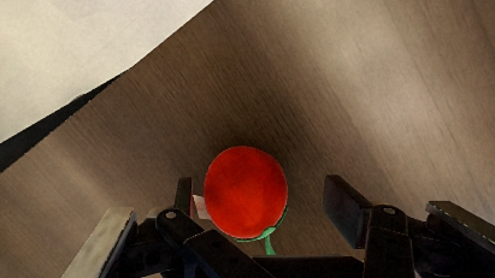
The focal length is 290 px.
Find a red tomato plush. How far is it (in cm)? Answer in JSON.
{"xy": [255, 189], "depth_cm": 15.2}
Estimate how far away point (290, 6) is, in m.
0.167
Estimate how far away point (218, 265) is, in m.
0.081
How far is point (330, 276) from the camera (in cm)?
8.5
